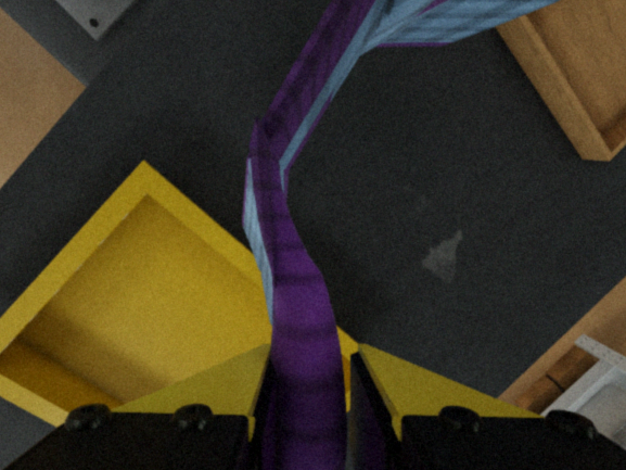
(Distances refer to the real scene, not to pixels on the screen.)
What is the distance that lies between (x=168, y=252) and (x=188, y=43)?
231 millimetres

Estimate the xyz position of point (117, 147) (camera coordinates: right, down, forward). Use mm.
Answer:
(-214, -96, 407)

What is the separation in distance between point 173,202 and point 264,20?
8.69 inches

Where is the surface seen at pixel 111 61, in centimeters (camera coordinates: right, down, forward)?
(-21.0, -18.0, 38.6)

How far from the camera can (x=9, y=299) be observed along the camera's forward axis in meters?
0.418

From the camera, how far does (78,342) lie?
446 millimetres

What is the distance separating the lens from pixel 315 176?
47.1 centimetres

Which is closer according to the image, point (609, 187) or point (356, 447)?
point (356, 447)

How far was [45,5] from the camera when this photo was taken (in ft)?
2.726

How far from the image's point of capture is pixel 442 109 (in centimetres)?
49.0

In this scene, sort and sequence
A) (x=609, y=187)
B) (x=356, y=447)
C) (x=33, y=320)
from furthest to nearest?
(x=609, y=187) > (x=33, y=320) > (x=356, y=447)

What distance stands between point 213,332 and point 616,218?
612 millimetres

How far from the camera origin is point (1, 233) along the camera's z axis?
400 mm

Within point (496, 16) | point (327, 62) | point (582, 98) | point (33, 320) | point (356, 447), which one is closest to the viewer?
point (356, 447)

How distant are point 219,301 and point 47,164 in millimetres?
244

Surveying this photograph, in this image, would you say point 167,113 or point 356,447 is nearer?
point 356,447

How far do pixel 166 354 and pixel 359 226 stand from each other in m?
0.296

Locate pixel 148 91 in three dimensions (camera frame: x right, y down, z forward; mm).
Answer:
(-177, -153, 402)

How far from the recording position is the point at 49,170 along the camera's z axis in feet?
1.300

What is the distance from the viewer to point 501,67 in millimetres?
496

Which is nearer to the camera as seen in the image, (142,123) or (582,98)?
(142,123)

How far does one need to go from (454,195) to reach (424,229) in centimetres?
5.9

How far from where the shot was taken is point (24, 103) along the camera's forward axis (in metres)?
0.998
